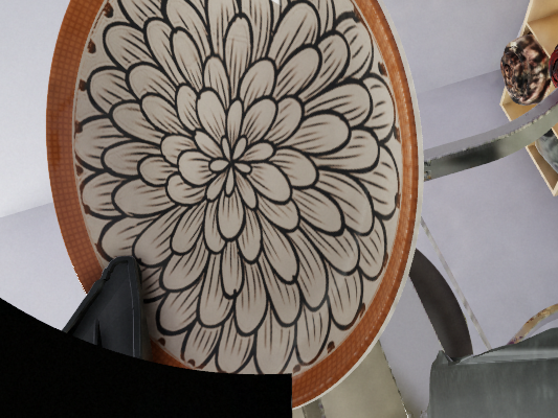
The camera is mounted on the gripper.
Question: Between the point at x=325, y=213 and the dark patterned rolled cloth seen at x=525, y=53, what's closest to the camera?
Answer: point at x=325, y=213

Question: Estimate how far from the lens the point at x=357, y=257 is. I need it in mm. Digits only.
Answer: 220

Question: Can you tell me whether the point at x=274, y=283 or the silver dish rack seen at x=521, y=137 is closer to the camera?
Answer: point at x=274, y=283

Question: How much farther into the scene does the point at x=503, y=342 lie than the point at x=458, y=337 in mm? Digits only.
Answer: 494

